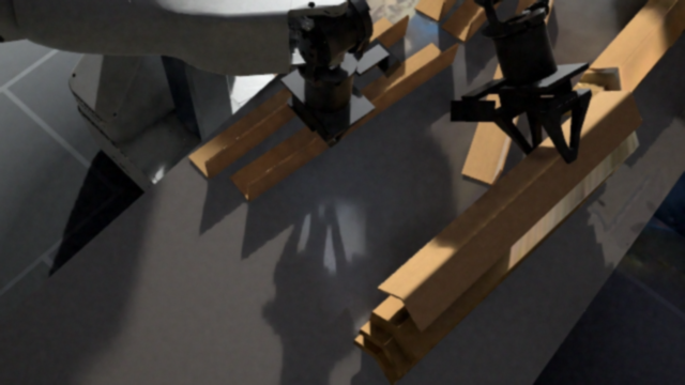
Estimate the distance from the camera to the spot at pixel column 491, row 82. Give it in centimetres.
Approx. 70.9 cm.

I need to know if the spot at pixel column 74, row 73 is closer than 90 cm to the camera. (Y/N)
N.

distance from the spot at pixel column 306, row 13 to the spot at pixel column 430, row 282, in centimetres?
Approx. 29.3 cm.

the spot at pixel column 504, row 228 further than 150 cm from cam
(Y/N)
N.

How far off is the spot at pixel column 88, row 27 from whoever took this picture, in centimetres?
Approx. 67.1 cm.

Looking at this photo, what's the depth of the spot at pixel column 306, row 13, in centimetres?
Approx. 66.2 cm.

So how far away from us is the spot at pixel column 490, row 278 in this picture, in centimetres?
Approx. 73.8 cm.

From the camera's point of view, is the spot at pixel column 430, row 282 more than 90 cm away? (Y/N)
N.

